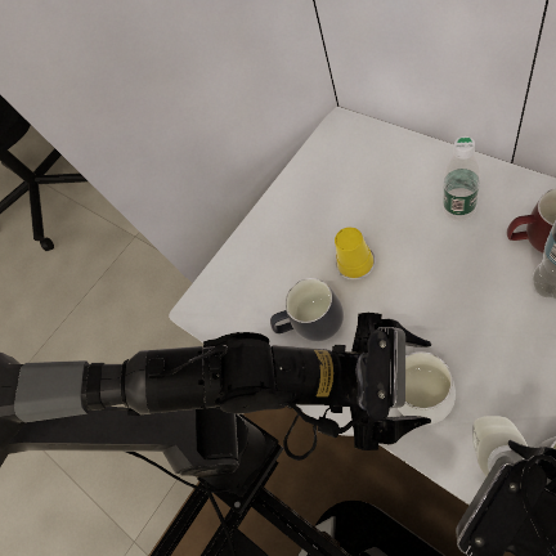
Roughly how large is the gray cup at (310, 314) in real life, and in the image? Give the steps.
Real size: about 10.5 cm
Edges: (285, 298), (336, 332)
Size in pixels = sqrt((336 - 285)^2 + (332 - 298)^2) = 61 px
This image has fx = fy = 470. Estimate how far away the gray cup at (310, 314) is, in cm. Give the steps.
Depth = focal length * real size / size in pixels = 470 * 10.5 / 61 = 80.9 cm
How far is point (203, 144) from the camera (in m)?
0.86
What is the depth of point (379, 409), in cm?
42.2
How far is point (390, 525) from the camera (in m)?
1.13
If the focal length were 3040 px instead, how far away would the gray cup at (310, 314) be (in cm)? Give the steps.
Depth = focal length * real size / size in pixels = 3040 * 10.5 / 61 = 523.3 cm
